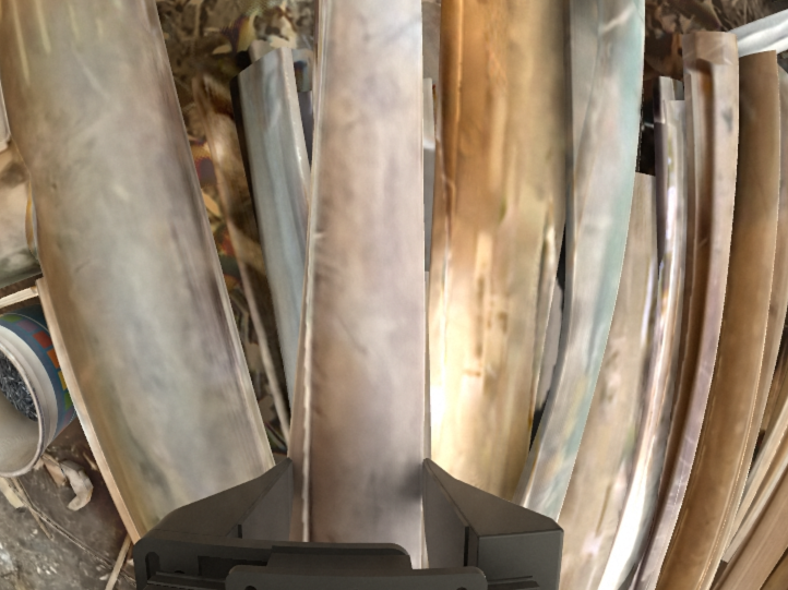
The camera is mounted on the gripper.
Input: how much do i slide the jaws over and up or down so they're lined up on the bamboo strip at [705, 275]
Use a full sentence.
Output: The horizontal and vertical correction to target the bamboo strip at [705, 275] is 0.187 meters right and 0.077 meters up.
Input: distance left right from fingers to the tan strip at [774, 525]? Use a full sentence.
Output: Laterally, the tan strip at [774, 525] lies away from the gripper tips by 0.279 meters right.
Input: Camera frame question: should the TCP go up or down to point at the tan strip at [774, 525]? Use a full sentence.
Output: As shown by the wrist cam, the gripper reaches the tan strip at [774, 525] in aim by moving down.
